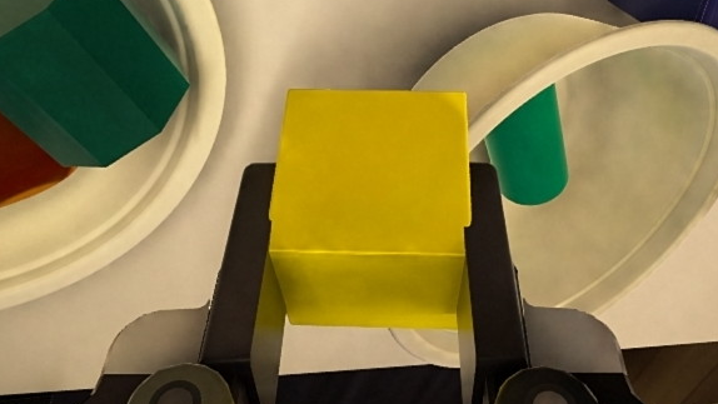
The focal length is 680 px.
I want to know how far the yellow block near (362, 155) is from the camera. Report lengths in inches. Tell me briefly.
Answer: 4.2 inches, roughly.
I want to know how far the dark green block near (98, 74) is from the camera. Report lengths in inches. Tell me briefly.
Answer: 6.0 inches, roughly.
How much jaw opening does the yellow block near (362, 155) require (inches)? Tell me briefly.
Answer: 1.2 inches wide.
